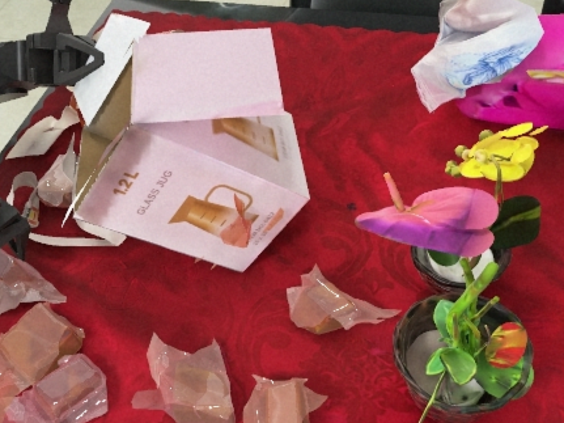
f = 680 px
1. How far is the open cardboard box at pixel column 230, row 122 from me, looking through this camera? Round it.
about 0.84 metres
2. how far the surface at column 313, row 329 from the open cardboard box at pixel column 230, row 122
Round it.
about 0.28 metres
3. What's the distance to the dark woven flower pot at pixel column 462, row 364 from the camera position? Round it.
about 0.69 metres
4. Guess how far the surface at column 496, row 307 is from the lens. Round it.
about 0.76 metres
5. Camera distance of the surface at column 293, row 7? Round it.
about 1.41 metres
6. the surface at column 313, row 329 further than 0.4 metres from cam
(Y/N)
Y
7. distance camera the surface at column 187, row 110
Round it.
about 0.74 metres
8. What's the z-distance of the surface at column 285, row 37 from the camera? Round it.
about 1.29 metres
